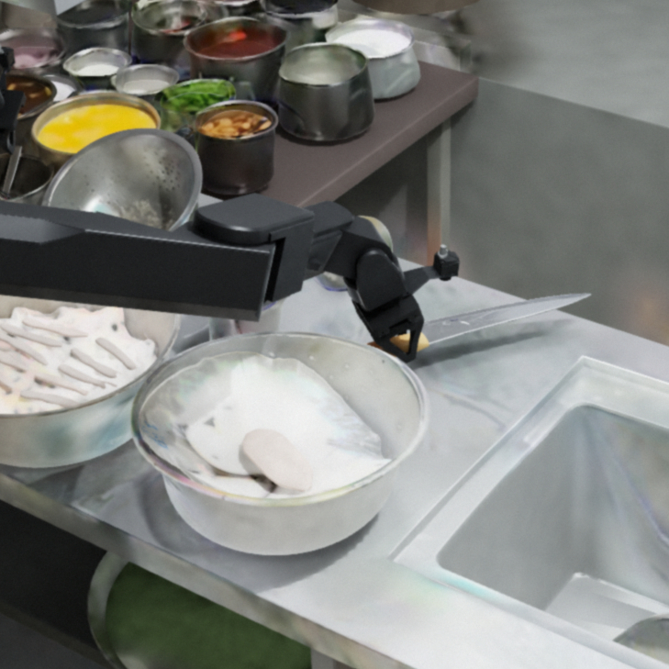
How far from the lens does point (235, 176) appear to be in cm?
276.3

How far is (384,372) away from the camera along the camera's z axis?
2.014 meters

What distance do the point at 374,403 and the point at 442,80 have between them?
123.2cm

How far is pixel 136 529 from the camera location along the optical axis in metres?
1.973

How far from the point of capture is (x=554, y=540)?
87.55 inches

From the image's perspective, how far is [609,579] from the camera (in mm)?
2281

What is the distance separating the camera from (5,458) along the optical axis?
2038 mm

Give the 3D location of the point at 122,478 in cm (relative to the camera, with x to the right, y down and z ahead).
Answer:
(-25.4, 17.3, 204.9)

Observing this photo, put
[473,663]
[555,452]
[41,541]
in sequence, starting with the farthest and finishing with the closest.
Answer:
[41,541], [555,452], [473,663]

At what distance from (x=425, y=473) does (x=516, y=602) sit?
0.228m

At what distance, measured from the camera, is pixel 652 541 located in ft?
7.261

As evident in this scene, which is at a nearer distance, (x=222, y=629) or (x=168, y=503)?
(x=168, y=503)

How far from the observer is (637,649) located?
2131 millimetres

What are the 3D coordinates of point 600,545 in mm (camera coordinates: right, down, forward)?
(352, 279, 2264)

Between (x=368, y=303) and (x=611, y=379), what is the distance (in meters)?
0.354

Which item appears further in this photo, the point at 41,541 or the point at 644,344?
the point at 41,541

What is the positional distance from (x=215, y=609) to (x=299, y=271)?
530 mm
